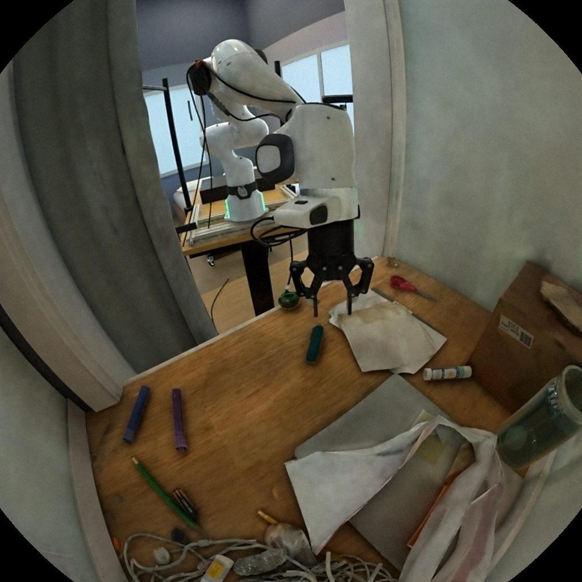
Operator: Please report the distance between the lens and the green pencil at (157, 487).
A. 25.3 centimetres B. 3.0 centimetres C. 6.1 centimetres D. 12.4 centimetres
Robot: A. 25.3 centimetres
Operator: Looking at this photo, what's the depth of the long whitish strip at (336, 485)?
A. 7.3 centimetres B. 43.2 centimetres C. 23.9 centimetres D. 13.2 centimetres
Robot: C. 23.9 centimetres
Operator: Need to know if the stained paper at (386, 322) is further from the camera than the tangled white cables at (335, 568).
A. Yes B. No
Robot: A. Yes
